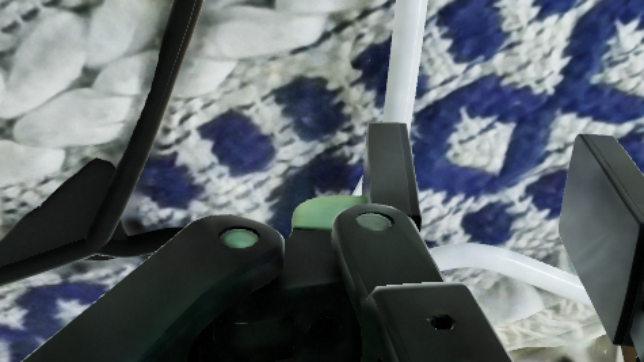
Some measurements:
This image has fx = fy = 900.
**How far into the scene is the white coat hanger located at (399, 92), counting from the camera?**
The depth of the white coat hanger located at (399, 92) is 204 mm.

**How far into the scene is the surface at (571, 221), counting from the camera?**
The depth of the surface at (571, 221) is 165 mm.

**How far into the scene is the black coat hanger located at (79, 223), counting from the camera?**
The depth of the black coat hanger located at (79, 223) is 236 mm.

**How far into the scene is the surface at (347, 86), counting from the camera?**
The depth of the surface at (347, 86) is 216 mm.

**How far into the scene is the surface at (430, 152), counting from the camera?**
The depth of the surface at (430, 152) is 232 mm.

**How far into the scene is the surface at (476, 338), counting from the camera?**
The depth of the surface at (476, 338) is 93 mm.

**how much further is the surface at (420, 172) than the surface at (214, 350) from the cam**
Depth-wise, the surface at (420, 172) exceeds the surface at (214, 350) by 114 mm.

